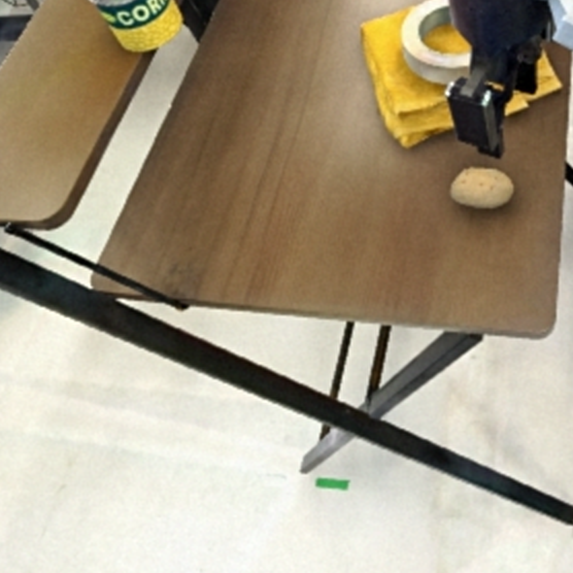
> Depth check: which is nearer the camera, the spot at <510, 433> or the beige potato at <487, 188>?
beige potato at <487, 188>
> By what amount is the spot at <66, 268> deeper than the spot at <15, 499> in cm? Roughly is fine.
25
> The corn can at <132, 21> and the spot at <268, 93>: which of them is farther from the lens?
spot at <268, 93>
